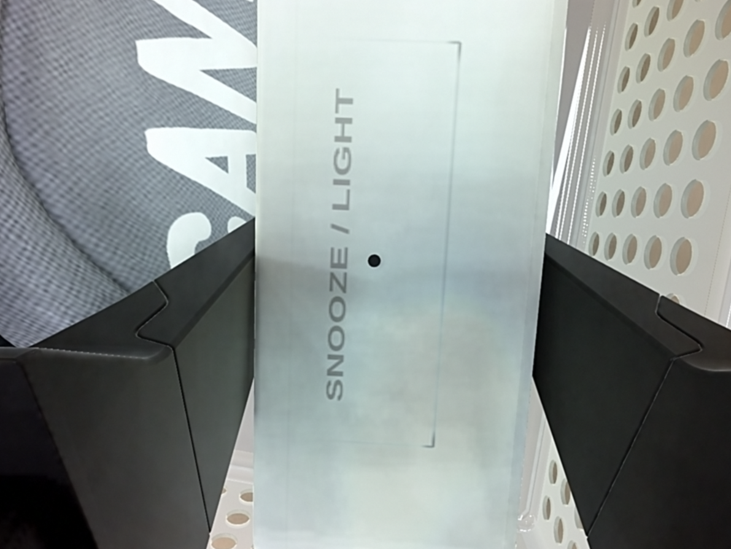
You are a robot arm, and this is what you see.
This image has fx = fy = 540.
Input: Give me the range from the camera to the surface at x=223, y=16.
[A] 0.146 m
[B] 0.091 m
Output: [A] 0.146 m
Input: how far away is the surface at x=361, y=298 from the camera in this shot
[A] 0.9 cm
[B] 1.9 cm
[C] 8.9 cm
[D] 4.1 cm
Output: [C] 8.9 cm
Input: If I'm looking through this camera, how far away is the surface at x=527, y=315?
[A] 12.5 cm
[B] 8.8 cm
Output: [B] 8.8 cm
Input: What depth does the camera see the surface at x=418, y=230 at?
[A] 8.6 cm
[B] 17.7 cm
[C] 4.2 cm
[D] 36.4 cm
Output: [A] 8.6 cm
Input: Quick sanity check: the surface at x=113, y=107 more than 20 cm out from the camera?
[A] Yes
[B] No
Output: [B] No
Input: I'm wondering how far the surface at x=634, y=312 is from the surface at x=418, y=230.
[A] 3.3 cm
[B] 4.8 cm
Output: [A] 3.3 cm
